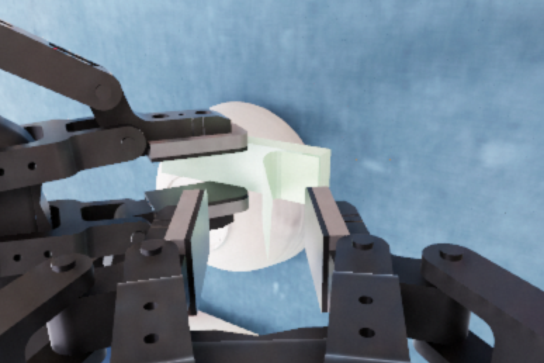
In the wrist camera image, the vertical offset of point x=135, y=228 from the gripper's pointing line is 1.2 centimetres down.
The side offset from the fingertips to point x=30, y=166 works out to 7.0 centimetres to the left.
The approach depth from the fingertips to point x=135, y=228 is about 2.2 centimetres.
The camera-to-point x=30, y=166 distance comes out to 15.8 centimetres.
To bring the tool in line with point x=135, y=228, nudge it left.
